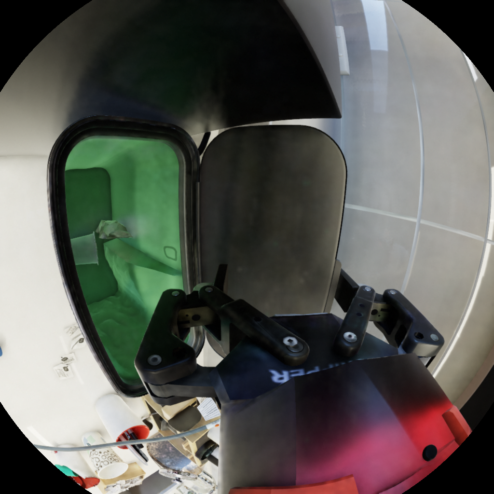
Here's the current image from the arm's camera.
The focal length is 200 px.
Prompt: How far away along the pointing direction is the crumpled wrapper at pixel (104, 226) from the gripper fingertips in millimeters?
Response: 71 mm

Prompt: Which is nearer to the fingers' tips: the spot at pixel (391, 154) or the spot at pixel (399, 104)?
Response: The spot at pixel (391, 154)

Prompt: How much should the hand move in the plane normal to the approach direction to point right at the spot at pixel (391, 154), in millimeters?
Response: 141 mm right, 120 mm up

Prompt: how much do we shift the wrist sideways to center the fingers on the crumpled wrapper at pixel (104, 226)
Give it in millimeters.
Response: 220 mm left

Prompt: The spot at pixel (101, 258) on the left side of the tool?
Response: Yes

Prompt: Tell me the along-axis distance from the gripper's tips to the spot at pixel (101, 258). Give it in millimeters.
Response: 101 mm

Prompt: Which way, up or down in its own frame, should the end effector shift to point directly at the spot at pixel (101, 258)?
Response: Down

